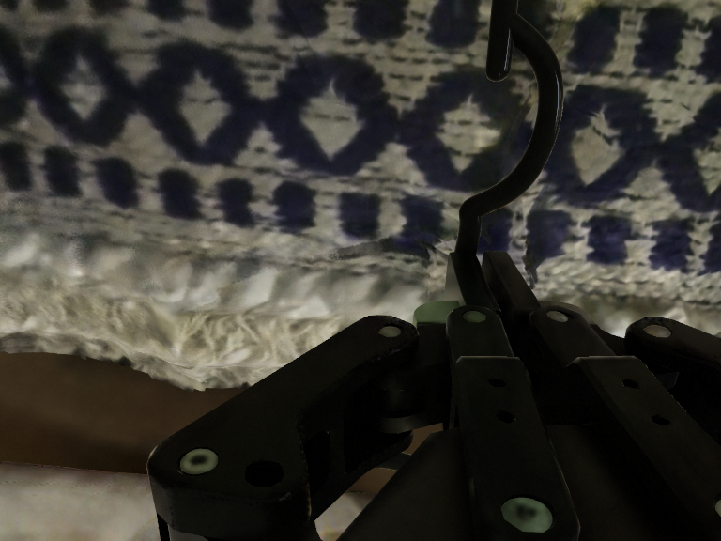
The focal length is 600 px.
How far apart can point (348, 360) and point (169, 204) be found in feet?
0.45

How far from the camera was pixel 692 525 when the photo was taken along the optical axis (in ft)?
0.24

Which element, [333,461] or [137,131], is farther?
[137,131]

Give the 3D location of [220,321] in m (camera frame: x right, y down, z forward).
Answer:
(-0.058, 0.021, 0.248)

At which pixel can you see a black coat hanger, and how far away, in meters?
[525,37], 0.139 meters

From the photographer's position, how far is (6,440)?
16.70 inches

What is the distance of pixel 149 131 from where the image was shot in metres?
0.21

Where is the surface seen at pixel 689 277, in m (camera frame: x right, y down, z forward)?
(0.117, 0.003, 0.213)

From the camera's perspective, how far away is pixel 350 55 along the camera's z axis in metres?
0.19

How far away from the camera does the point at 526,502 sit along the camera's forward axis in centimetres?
7.3

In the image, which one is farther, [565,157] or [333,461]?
[565,157]

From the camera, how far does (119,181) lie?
22.5cm

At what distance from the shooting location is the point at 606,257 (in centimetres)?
21.1

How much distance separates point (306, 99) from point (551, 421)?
0.13m

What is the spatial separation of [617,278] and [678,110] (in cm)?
5.9

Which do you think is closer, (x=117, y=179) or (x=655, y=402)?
(x=655, y=402)

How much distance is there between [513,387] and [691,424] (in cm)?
2.6

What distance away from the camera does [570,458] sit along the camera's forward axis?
0.09 meters
